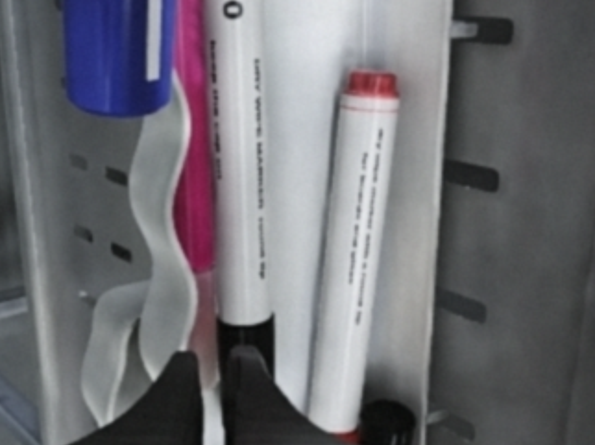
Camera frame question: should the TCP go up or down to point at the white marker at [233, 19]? up
